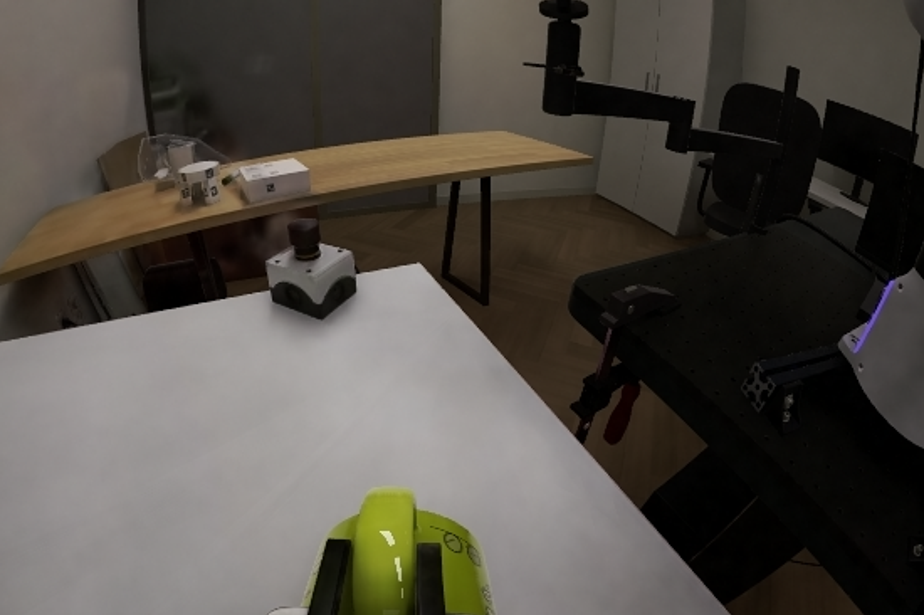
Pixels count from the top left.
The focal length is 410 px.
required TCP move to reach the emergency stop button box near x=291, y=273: Left by 5.1 inches, up by 1.1 inches and forward by 13.8 inches.
